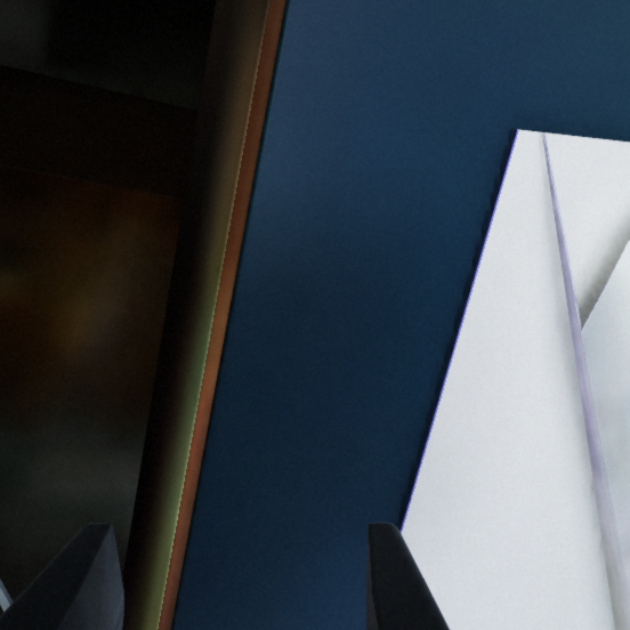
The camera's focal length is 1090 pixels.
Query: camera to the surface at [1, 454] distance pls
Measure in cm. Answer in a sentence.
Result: It's 62.0 cm away.
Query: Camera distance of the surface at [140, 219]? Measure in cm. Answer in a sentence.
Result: Its depth is about 59.7 cm.
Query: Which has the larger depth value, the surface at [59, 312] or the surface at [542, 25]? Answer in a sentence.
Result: The surface at [59, 312] is further.
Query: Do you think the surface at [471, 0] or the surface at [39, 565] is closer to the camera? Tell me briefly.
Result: Should be the surface at [471, 0].
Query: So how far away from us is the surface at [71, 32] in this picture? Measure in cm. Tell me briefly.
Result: 85.6 cm.
